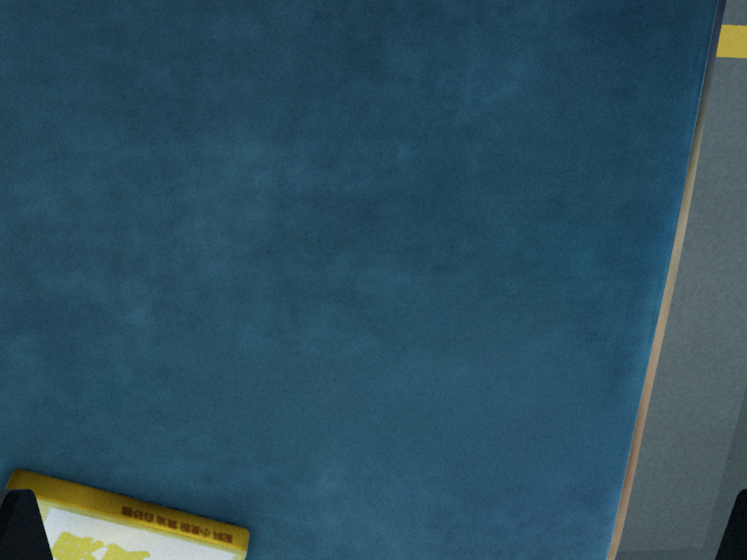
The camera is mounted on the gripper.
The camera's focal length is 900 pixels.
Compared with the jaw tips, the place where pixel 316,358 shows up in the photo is higher.
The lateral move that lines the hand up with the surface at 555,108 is 0.088 m to the right.
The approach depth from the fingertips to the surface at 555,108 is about 0.289 m.
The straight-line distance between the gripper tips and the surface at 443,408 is 0.396 m.
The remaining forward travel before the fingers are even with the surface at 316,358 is 0.286 m.
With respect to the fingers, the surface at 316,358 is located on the left.
